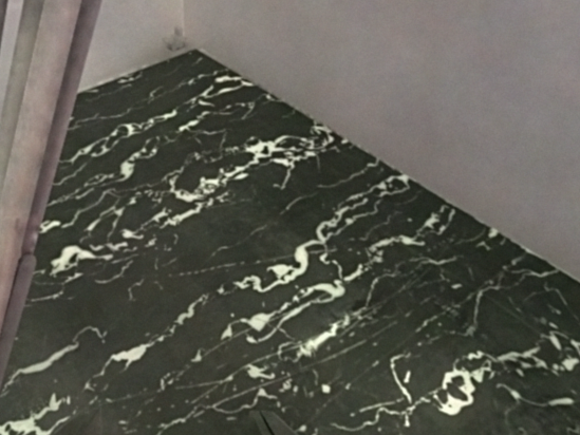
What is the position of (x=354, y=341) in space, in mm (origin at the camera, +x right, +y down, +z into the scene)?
(48, 101, 492)

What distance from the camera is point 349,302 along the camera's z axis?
521mm

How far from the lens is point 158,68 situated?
2.584 feet

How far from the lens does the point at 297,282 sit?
1.740ft

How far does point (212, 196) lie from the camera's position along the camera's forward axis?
23.72 inches

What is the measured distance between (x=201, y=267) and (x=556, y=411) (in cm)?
29.7

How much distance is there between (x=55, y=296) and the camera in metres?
0.49

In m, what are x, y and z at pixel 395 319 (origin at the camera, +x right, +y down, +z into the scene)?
(0.084, 0.086, 0.514)

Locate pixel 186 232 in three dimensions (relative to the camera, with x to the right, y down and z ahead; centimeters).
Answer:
(-10.5, 1.5, 56.0)

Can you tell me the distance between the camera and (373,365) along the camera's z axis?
477 mm

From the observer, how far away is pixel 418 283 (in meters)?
0.55

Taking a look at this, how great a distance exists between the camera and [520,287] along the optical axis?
55.6cm

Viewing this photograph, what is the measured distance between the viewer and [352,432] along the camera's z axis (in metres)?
0.43
